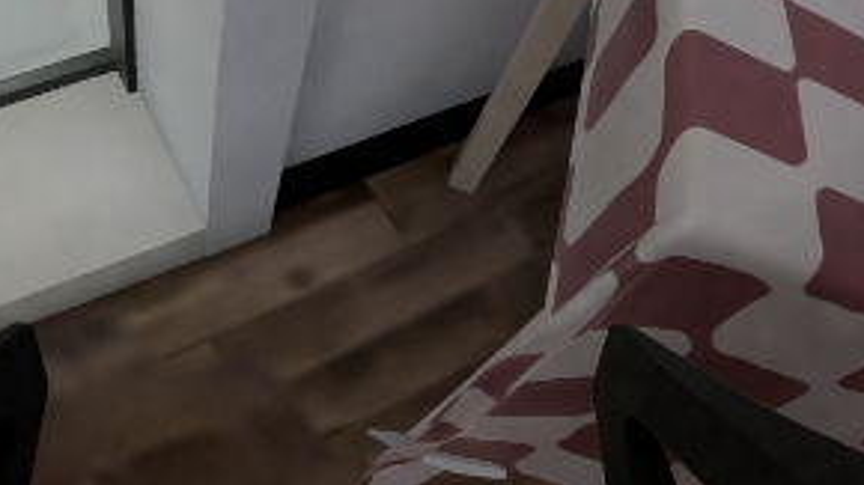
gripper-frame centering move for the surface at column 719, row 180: 6.4 inches to the right, 2.6 inches down
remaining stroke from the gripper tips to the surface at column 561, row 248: 8.6 inches
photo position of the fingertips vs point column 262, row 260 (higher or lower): lower
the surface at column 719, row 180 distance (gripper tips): 9.6 inches
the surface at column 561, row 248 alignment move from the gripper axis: 4.5 inches to the right, 5.2 inches down
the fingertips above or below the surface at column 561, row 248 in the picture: below
